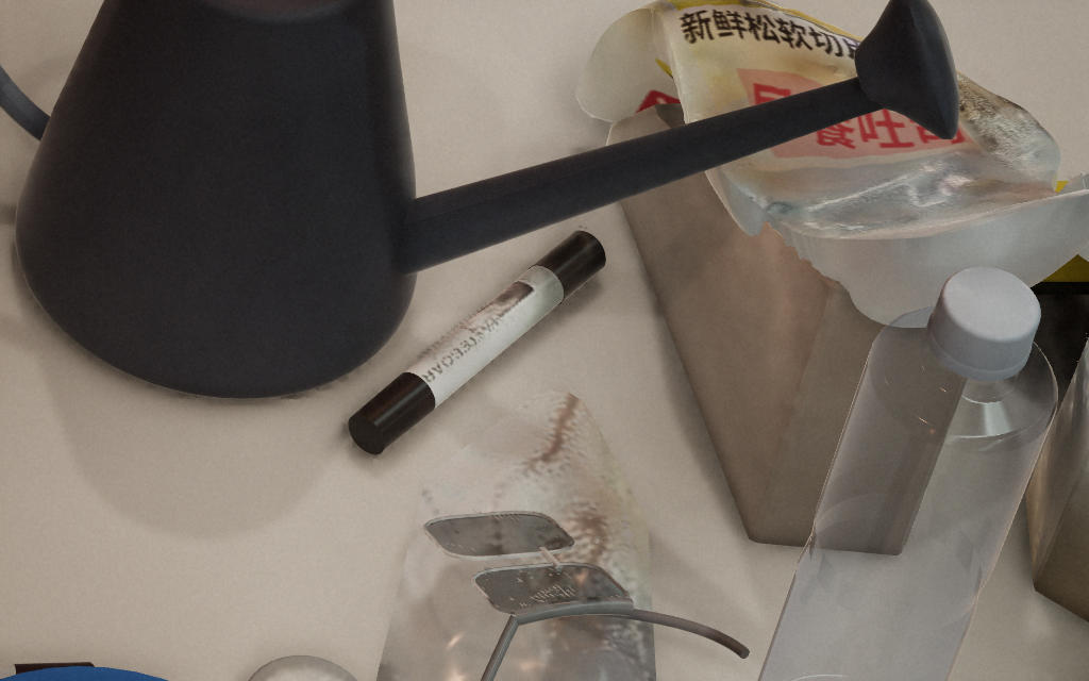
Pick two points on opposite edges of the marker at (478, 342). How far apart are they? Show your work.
Physical size ≈ 1.9 cm
Endpoints: (459, 320), (492, 359)
Size in pixels = √((492 - 459)² + (359 - 320)²) = 51 px
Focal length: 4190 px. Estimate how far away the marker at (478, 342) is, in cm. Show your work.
Distance from the camera = focal length × physical size / size in pixels = 4190 × 1.9 / 51 = 156.1 cm
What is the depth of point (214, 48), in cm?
143.0
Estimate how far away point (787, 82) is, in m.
1.55
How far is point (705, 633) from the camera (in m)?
1.46
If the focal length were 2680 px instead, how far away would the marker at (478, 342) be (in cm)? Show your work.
Distance from the camera = focal length × physical size / size in pixels = 2680 × 1.9 / 51 = 99.8 cm
